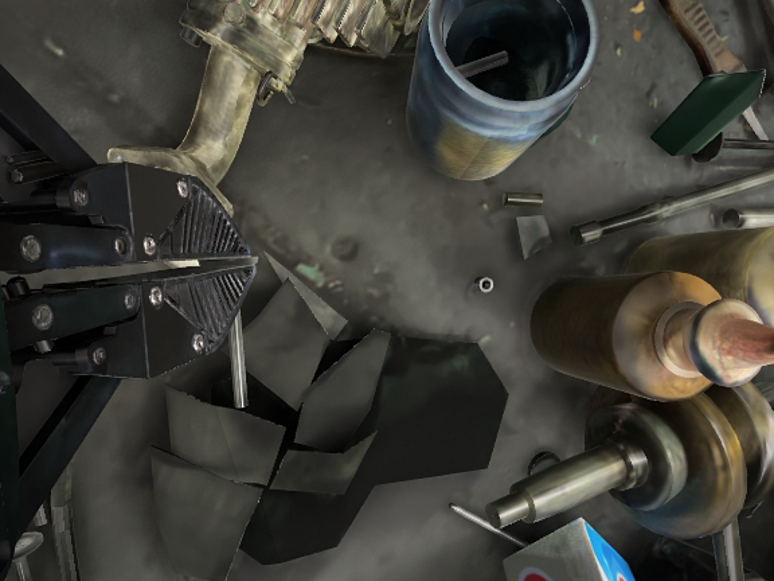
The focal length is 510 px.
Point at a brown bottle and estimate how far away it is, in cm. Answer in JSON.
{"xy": [577, 316], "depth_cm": 24.3}
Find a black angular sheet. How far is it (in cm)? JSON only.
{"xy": [403, 389], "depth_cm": 27.7}
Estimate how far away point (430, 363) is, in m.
0.281
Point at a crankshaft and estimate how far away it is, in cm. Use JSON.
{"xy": [702, 483], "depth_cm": 24.3}
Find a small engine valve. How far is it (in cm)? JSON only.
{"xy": [239, 389], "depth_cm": 20.3}
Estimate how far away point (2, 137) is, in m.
0.098
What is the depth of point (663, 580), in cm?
30.1
